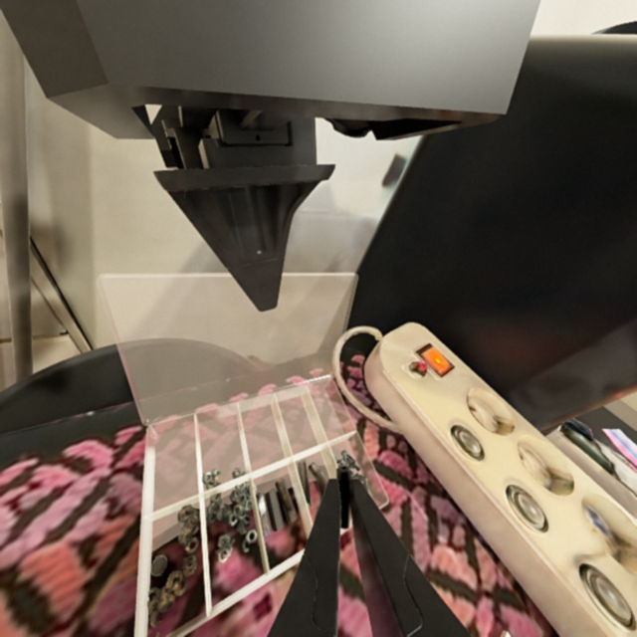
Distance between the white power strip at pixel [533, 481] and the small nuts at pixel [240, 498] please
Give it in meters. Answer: 0.200 m.
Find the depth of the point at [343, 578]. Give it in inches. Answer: 5.1 in.
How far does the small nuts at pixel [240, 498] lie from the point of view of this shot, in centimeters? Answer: 13.5 cm.
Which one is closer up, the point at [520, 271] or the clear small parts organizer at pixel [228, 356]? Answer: The clear small parts organizer at pixel [228, 356].
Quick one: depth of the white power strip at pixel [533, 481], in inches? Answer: 6.2 in.
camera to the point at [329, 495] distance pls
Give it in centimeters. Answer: 8.9 cm.
